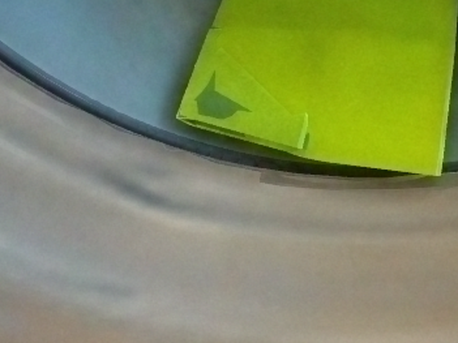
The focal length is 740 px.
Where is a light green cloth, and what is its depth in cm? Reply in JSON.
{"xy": [341, 94], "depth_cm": 19.1}
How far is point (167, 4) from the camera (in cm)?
22.0
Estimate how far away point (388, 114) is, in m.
0.188
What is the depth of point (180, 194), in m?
0.193
